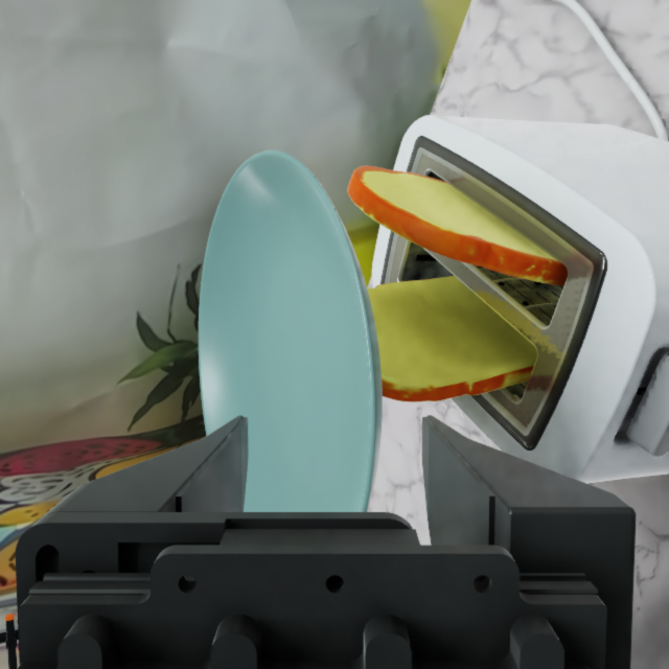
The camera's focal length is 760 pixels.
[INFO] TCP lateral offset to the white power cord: 20.2 centimetres to the right
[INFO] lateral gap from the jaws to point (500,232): 7.8 centimetres to the right
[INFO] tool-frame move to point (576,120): 17.8 centimetres to the right, 15.2 centimetres up, 37.4 centimetres forward
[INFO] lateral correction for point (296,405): Left
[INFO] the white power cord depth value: 48.8 centimetres
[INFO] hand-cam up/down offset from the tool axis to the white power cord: 14.8 centimetres up
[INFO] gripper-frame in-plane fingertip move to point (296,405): 1.7 centimetres to the left, 1.5 centimetres down
